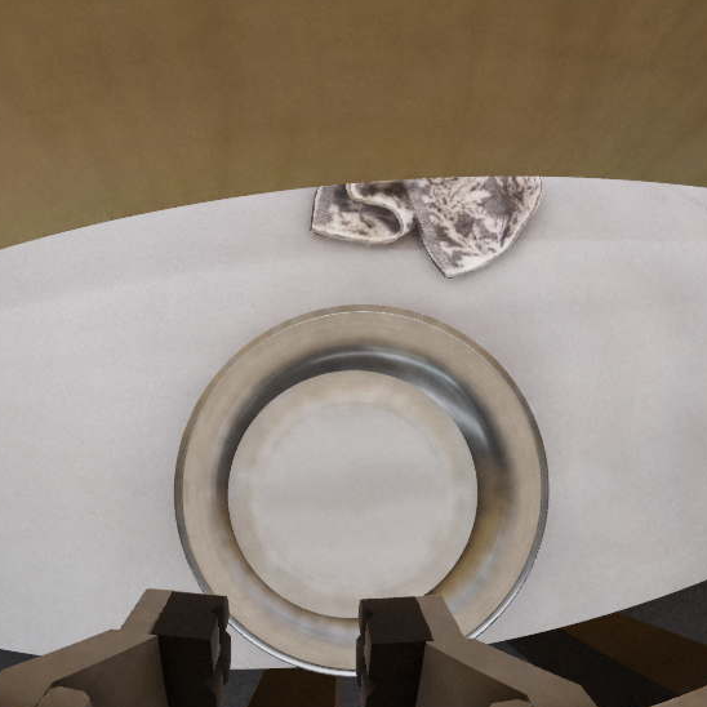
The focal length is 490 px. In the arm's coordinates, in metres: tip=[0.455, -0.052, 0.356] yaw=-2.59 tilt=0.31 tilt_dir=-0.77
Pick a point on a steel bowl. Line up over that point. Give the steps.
Steel bowl: at (390, 351)
Going straight down, the gripper lands at: (332, 523)
Error right in the image ≈ 0.050 m
Error up in the image ≈ 0.152 m
Image right, in the arm's axes = (cos(yaw), sin(yaw)) = (cos(-2.59), sin(-2.59)) = (-0.852, -0.524)
Image up, in the arm's axes = (-sin(yaw), cos(yaw)) = (0.524, -0.852)
Move = error right × image right + error up × image up = 0.050 × (-0.852, -0.524) + 0.152 × (0.524, -0.852) = (0.037, -0.156) m
Target = tip + move = (0.455, -0.052) + (0.037, -0.156) = (0.492, -0.208) m
Length of the move = √(0.037² + (-0.156)²) = 0.160 m
Lined up to begin with (within 0.02 m)? 0.160 ≥ 0.02, so no
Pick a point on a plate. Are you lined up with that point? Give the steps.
Plate: at (374, 488)
Going straight down, the gripper lands at: (332, 523)
Error right in the image ≈ 0.036 m
Error up in the image ≈ 0.030 m
Image right, in the arm's axes = (cos(yaw), sin(yaw)) = (cos(-2.59), sin(-2.59)) = (-0.852, -0.524)
Image up, in the arm's axes = (-sin(yaw), cos(yaw)) = (0.524, -0.852)
Move = error right × image right + error up × image up = 0.036 × (-0.852, -0.524) + 0.030 × (0.524, -0.852) = (-0.015, -0.044) m
Target = tip + move = (0.455, -0.052) + (-0.015, -0.044) = (0.440, -0.096) m
Length of the move = √((-0.015)² + (-0.044)²) = 0.046 m
Lined up (within 0.02 m)? 0.046 ≥ 0.02, so no
